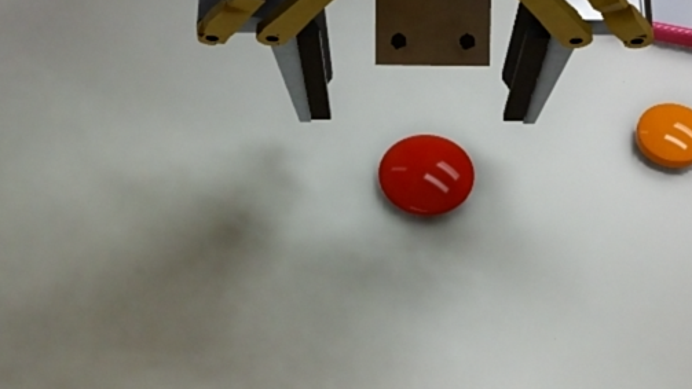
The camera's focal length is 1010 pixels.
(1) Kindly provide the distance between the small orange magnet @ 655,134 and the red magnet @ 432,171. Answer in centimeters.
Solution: 9.4
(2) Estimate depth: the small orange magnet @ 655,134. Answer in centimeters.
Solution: 41.2
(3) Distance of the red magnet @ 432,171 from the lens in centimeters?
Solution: 40.5
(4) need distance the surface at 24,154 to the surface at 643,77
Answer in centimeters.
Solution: 26.8
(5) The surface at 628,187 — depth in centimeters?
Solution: 41.0
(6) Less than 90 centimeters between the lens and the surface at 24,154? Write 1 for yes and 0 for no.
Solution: 1
